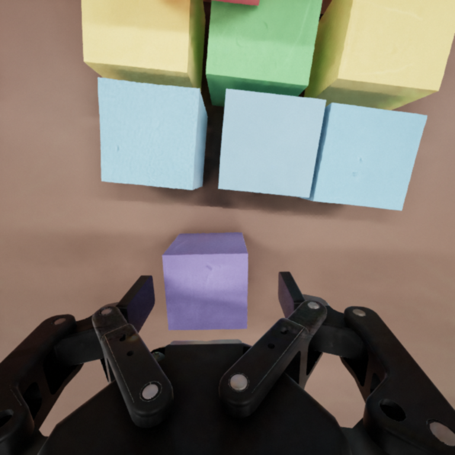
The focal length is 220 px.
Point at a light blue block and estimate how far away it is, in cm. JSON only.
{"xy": [154, 149], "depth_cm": 13.7}
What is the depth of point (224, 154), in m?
0.139
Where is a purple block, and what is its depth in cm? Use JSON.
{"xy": [220, 294], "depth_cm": 16.0}
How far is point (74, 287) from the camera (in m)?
0.224
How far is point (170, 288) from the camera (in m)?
0.159
